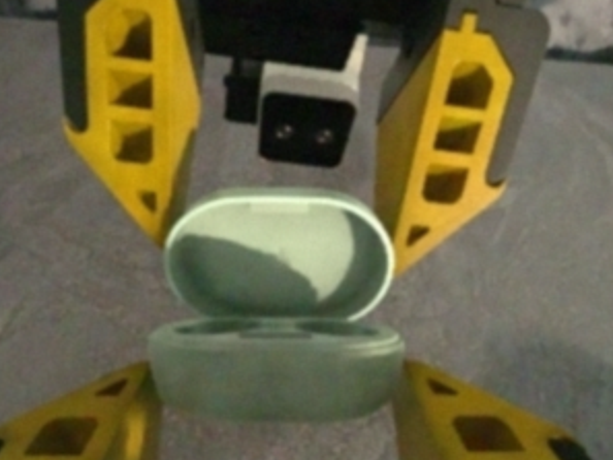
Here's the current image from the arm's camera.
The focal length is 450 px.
### Is the light green charging case at (242, 258) set back farther from the camera than the surface at (31, 225)? Reply YES or NO.
NO.

### Camera distance of the surface at (98, 312)? Reply in plain English.
I'd say 8.3 inches.

### So how far away from us is the surface at (550, 141) in this picture? Reply in plain English.
Its depth is about 14.1 inches.

### Which is the closer of the two, the surface at (605, 52) or the surface at (351, 232)? Reply in plain English.
That's the surface at (351, 232).

